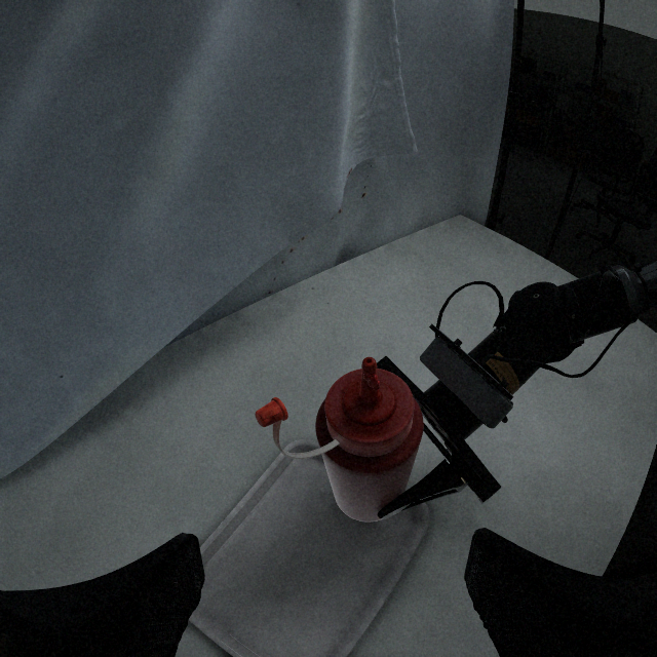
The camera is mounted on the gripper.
what is distance of the surface at column 49, row 86 to the camera
Use a full sentence.
The camera sees the surface at column 49, row 86 at a depth of 18.8 cm.
what is distance of the red sauce bottle at column 374, row 492 to the camera
Use a full sentence.
The camera sees the red sauce bottle at column 374, row 492 at a depth of 21.3 cm.
what is distance of the surface at column 303, row 83 to the camera
Use a full sentence.
The camera sees the surface at column 303, row 83 at a depth of 33.7 cm.
what is distance of the surface at column 285, row 283 to the camera
Use a full sentence.
The camera sees the surface at column 285, row 283 at a depth of 63.1 cm.
what is distance of the surface at column 256, row 588 to the camera
Use a full sentence.
The camera sees the surface at column 256, row 588 at a depth of 27.4 cm.
what is distance of the surface at column 510, row 384 to the camera
Use a full sentence.
The camera sees the surface at column 510, row 384 at a depth of 25.5 cm.
